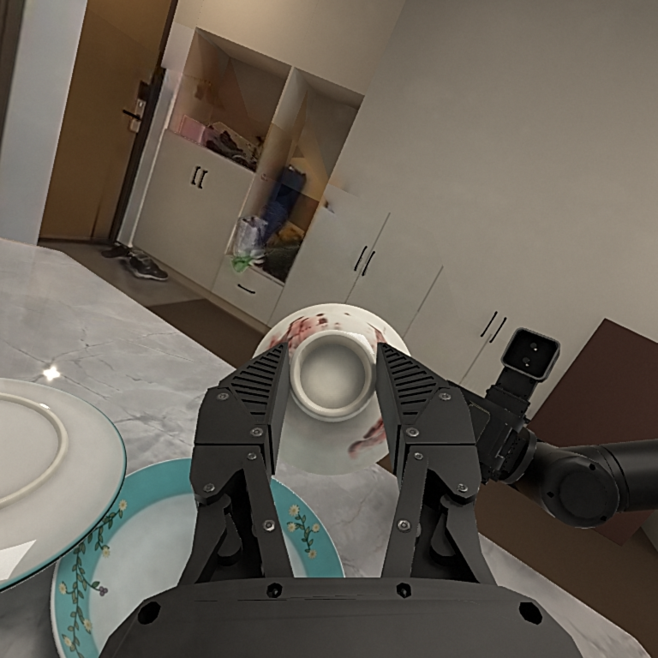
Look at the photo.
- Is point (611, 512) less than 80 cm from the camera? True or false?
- True
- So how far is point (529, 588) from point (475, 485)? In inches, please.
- 18.0 in
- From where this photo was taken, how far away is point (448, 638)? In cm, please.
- 6.5 cm
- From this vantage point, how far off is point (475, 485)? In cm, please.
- 11.4 cm
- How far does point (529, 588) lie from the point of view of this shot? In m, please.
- 0.445 m
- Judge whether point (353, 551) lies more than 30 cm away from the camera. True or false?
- True
